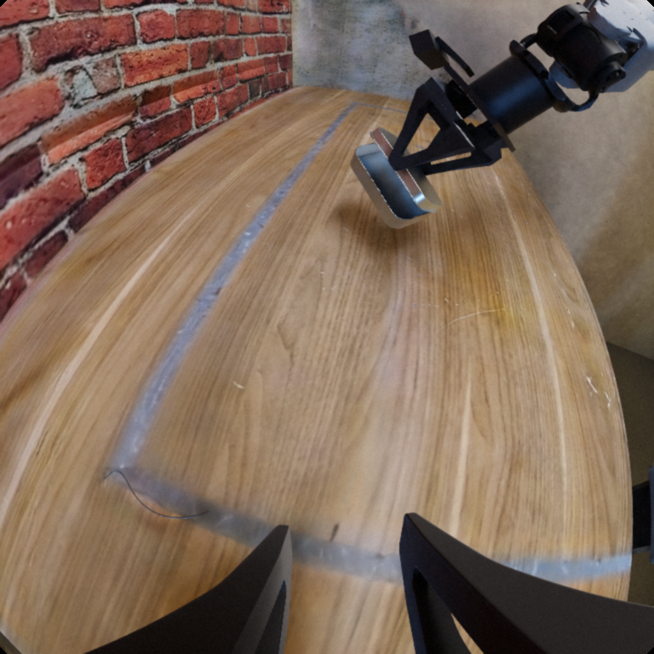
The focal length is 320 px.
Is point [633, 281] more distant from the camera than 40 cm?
yep
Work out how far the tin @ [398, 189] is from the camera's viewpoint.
about 31.0 cm
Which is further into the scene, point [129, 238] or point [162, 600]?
point [129, 238]
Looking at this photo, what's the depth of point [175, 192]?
about 40.4 cm
